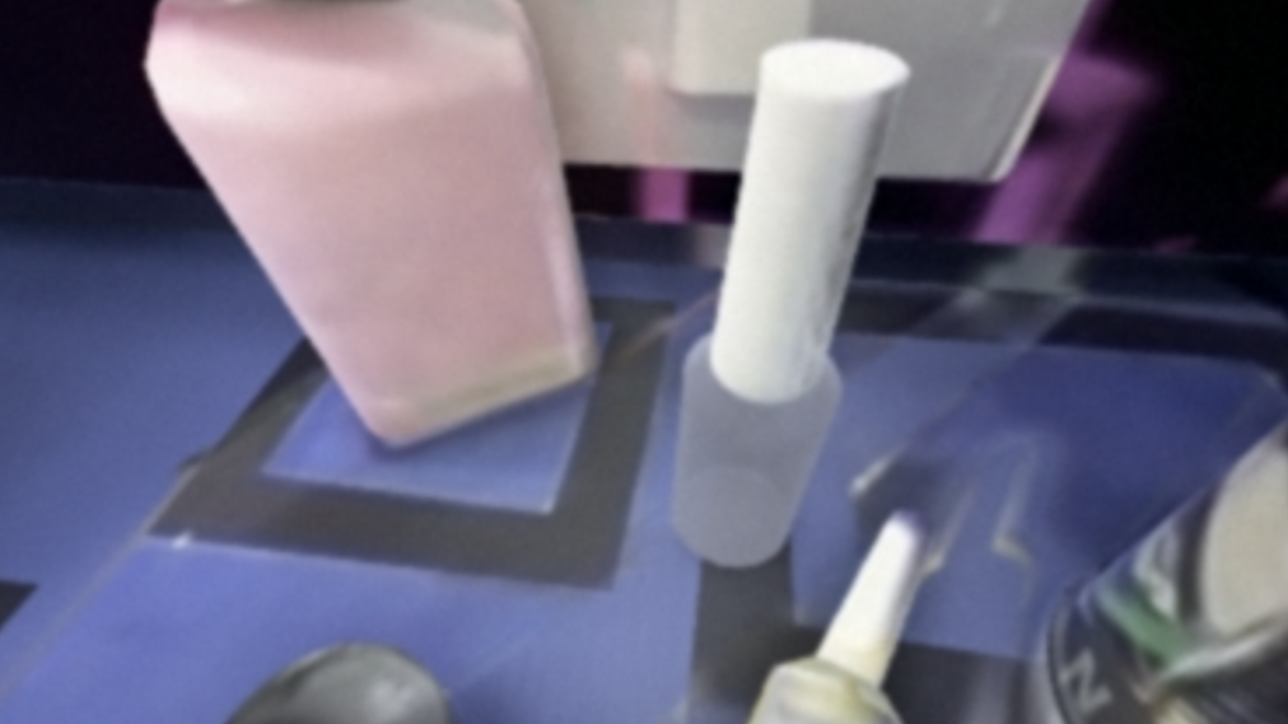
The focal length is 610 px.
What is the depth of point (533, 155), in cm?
11.1
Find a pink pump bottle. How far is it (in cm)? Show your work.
Position in the image: (372, 89)
Edge pixels: (231, 220), (552, 121)
Span in the image = sqrt((552 - 231)^2 + (220 - 121)^2) = 336 px
Physical span: about 5.7 cm
Depth = focal length * physical span / span in the image = 610 * 5.7 / 336 = 10.3 cm
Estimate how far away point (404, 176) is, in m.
0.10
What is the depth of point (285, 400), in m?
0.15
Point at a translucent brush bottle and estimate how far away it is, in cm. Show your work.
Position in the image: (764, 445)
Edge pixels: (679, 441), (811, 469)
Span in the image = sqrt((811 - 679)^2 + (469 - 441)^2) = 135 px
Physical span: about 2.1 cm
Depth = focal length * physical span / span in the image = 610 * 2.1 / 135 = 9.5 cm
